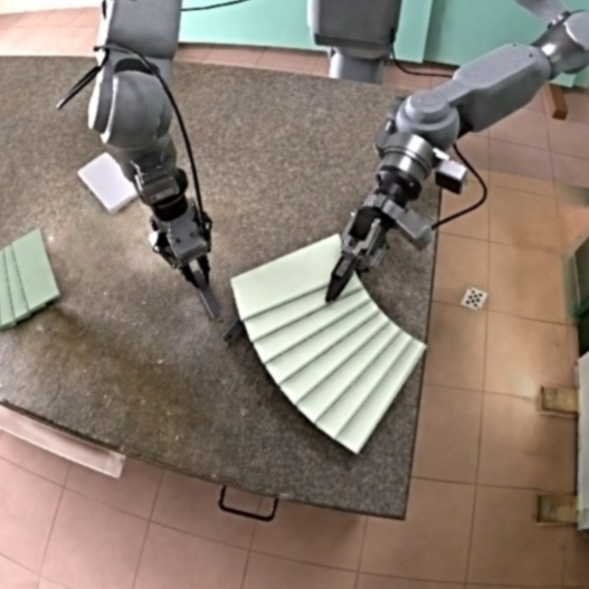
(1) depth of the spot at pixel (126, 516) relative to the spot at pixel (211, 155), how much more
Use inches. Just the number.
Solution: 13.9
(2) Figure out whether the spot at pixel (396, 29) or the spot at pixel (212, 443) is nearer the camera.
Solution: spot at pixel (212, 443)
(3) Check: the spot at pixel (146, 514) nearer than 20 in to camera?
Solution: no
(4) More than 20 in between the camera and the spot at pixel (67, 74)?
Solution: yes
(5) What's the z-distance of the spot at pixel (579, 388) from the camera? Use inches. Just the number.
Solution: 53.5
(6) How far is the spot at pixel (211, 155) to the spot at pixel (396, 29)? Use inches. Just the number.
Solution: 19.4
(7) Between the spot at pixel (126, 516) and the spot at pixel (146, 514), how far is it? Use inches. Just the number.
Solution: 2.5
